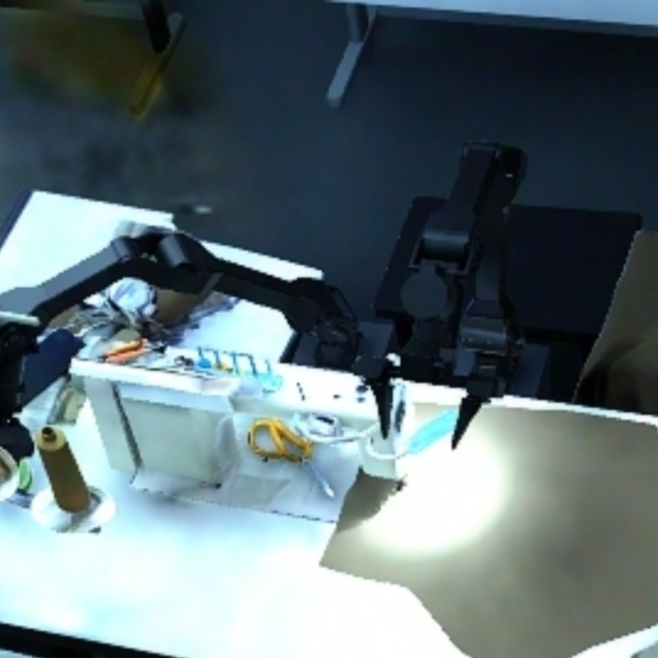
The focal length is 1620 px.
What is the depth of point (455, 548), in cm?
230.4
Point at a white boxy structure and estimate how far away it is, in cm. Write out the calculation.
Pixel: (148, 428)
Opposite edges: (93, 411), (414, 458)
Span in pixels = sqrt((414 - 93)^2 + (458 - 411)^2) = 324 px
True span ≈ 47.8 cm
Distance = focal length * true span / span in pixels = 1620 * 47.8 / 324 = 239.0 cm
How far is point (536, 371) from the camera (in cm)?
248.2
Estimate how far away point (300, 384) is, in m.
2.251
